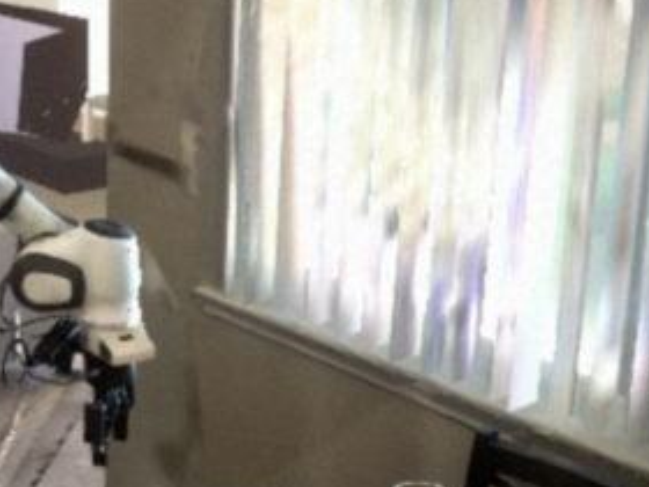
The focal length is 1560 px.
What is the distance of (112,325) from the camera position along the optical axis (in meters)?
2.142

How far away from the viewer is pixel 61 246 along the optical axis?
2.126 m

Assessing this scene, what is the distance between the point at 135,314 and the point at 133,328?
0.065 feet

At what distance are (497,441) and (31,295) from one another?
900 millimetres

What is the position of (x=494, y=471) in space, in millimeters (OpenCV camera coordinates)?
(287, 385, 2637)

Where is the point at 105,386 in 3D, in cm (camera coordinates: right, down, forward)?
(-30.8, 20.1, 217.7)

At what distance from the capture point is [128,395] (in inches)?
90.26

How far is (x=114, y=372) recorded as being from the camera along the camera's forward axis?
2.172 m

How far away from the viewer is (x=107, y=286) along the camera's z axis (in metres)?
2.122

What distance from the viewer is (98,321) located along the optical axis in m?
2.139

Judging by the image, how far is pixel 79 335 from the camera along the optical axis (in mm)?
2169

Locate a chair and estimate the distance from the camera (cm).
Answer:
(494, 455), 262.6 cm

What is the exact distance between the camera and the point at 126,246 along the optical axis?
6.964 ft
